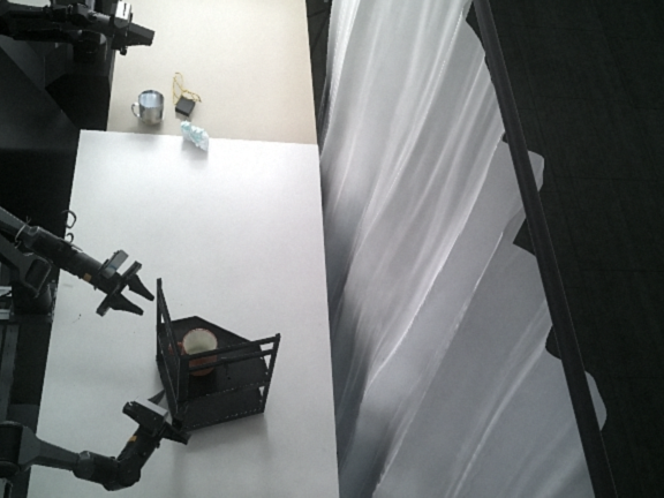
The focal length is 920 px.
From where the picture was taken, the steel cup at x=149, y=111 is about 284 cm away.
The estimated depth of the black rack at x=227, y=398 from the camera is 237 cm.
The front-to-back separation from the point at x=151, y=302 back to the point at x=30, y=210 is 81 cm.
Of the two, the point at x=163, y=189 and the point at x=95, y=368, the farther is the point at x=163, y=189.
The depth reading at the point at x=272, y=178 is 284 cm.
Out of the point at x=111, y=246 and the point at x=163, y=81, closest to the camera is the point at x=111, y=246.
